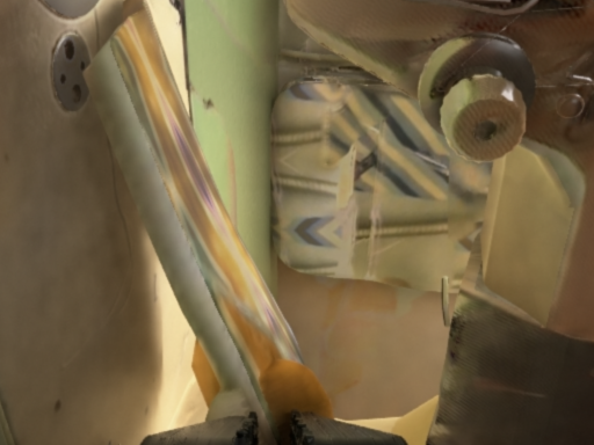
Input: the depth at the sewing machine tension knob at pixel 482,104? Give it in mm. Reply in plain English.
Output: About 136 millimeters from the camera.
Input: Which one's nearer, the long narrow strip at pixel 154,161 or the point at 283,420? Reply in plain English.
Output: Looks like the long narrow strip at pixel 154,161.
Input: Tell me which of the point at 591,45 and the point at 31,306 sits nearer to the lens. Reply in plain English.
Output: I'd say the point at 591,45.
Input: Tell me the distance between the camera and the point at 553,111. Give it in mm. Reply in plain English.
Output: Its depth is about 163 millimeters.
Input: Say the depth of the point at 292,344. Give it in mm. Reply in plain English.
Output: Its depth is about 212 millimeters.
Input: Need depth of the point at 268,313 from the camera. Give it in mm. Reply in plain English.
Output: Approximately 196 millimeters.
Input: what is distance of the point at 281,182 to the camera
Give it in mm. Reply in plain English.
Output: 558 millimeters, roughly.
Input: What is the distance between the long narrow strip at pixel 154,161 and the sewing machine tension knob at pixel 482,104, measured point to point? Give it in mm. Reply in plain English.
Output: Roughly 75 millimeters in a straight line.
